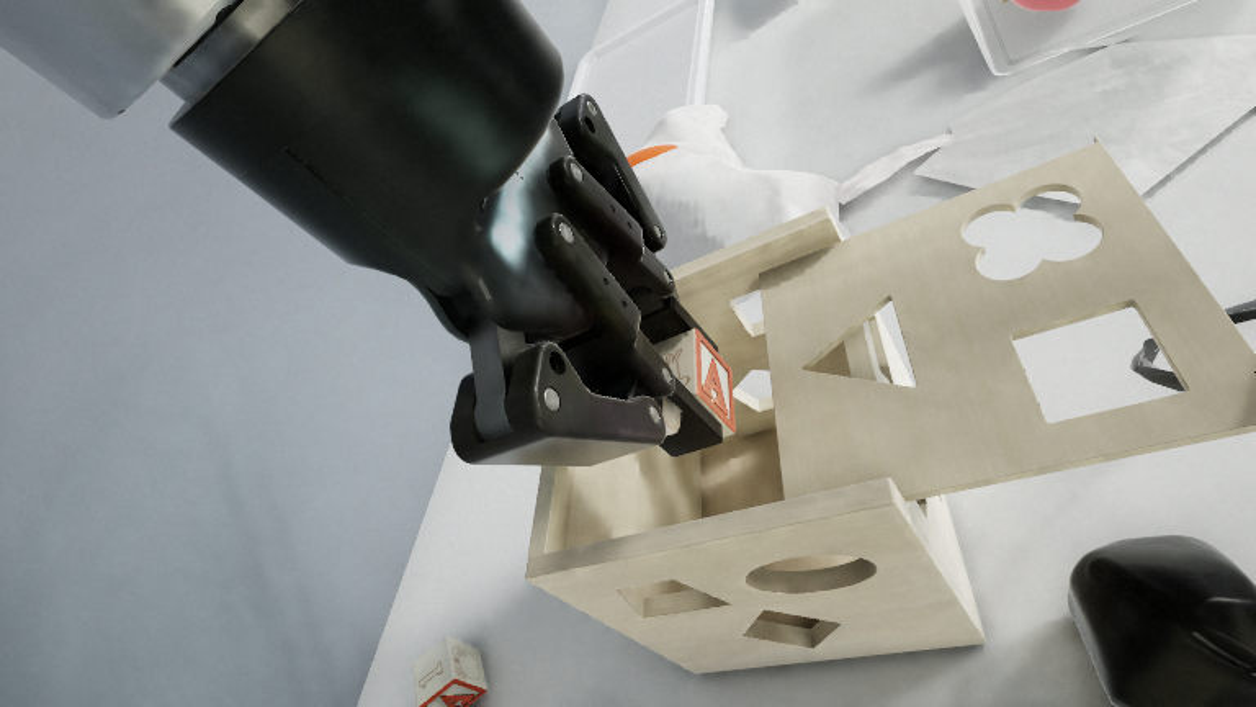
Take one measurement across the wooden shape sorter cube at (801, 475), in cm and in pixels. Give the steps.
Actual size ≈ 24.6 cm
Opposite edges: (603, 621), (1156, 216)
Size in pixels = √((1156 − 603)² + (621 − 216)²) = 685 px
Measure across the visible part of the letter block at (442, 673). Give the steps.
Actual size ≈ 4.1 cm
Opposite edges: (414, 677), (482, 668)
Size in pixels = √((482 − 414)² + (677 − 668)²) = 69 px
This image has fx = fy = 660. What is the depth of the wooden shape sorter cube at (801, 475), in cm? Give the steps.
Depth = focal length × actual size ÷ size in pixels = 660 × 24.6 ÷ 685 = 23.7 cm
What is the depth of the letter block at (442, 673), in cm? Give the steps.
Depth = focal length × actual size ÷ size in pixels = 660 × 4.1 ÷ 69 = 39.2 cm
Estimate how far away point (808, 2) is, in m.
0.69
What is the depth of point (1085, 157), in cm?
24.1
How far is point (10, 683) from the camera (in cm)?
31.8
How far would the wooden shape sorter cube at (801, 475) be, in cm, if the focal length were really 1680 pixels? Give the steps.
Depth = focal length × actual size ÷ size in pixels = 1680 × 24.6 ÷ 685 = 60.3 cm
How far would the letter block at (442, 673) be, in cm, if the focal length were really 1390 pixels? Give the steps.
Depth = focal length × actual size ÷ size in pixels = 1390 × 4.1 ÷ 69 = 82.6 cm
